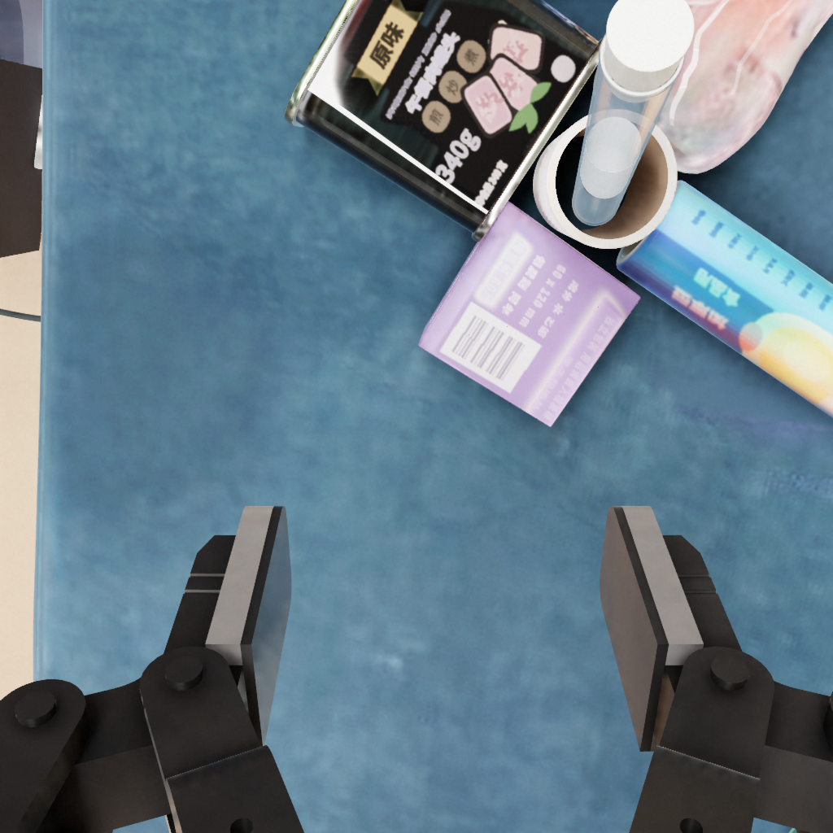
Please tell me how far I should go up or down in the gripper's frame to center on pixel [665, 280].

Move 0.043 meters down.

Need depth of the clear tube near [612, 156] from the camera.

Roughly 0.301 meters from the viewpoint.

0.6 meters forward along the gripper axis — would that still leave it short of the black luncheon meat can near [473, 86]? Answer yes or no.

No.

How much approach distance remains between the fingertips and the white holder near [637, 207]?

Something like 0.236 meters.

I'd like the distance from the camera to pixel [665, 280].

It's about 0.401 meters away.

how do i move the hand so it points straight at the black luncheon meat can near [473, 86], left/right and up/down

About 0.017 meters right and 0.031 meters up.

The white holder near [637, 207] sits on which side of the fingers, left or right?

Right, judging by the image.

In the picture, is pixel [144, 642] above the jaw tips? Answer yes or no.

No.

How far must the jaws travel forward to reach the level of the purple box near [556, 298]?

0.233 meters from the fingertips.

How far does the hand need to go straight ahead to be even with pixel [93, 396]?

That'd be 0.273 meters.

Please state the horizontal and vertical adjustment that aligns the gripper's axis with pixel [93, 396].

Move the gripper 0.161 meters left and 0.118 meters down.

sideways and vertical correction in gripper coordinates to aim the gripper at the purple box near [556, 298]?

It's 0.052 meters right and 0.050 meters down.

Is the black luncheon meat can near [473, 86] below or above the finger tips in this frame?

In the frame, the black luncheon meat can near [473, 86] is above the finger tips.

